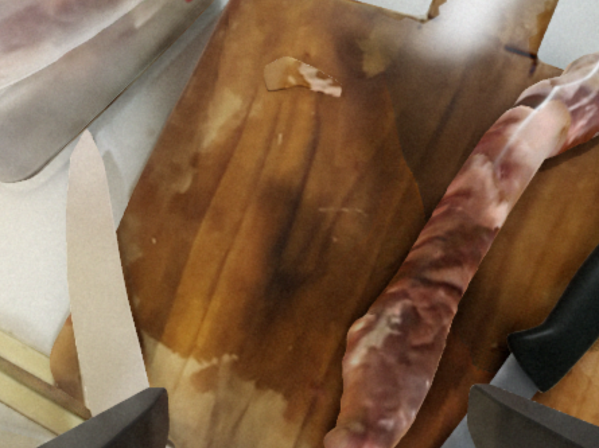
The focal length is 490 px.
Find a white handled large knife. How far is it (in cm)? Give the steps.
Pixel: (86, 224)
Edges: (67, 277), (121, 266)
Size in pixels = √((121 - 67)² + (277 - 266)²) = 55 px
Real size ≈ 3.2 cm
Depth = focal length · real size / size in pixels = 490 · 3.2 / 55 = 28.5 cm
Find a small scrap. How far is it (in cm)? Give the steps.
Pixel: (296, 76)
Edges: (263, 72), (336, 79)
Size in pixels = √((336 - 263)² + (79 - 72)²) = 73 px
Real size ≈ 4.7 cm
Depth = focal length · real size / size in pixels = 490 · 4.7 / 73 = 31.5 cm
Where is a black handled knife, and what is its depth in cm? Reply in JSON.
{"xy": [539, 346], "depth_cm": 24.9}
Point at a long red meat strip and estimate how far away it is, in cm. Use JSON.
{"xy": [462, 228], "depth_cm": 26.0}
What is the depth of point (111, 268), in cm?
28.6
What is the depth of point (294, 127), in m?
0.301
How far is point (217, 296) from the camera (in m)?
0.283
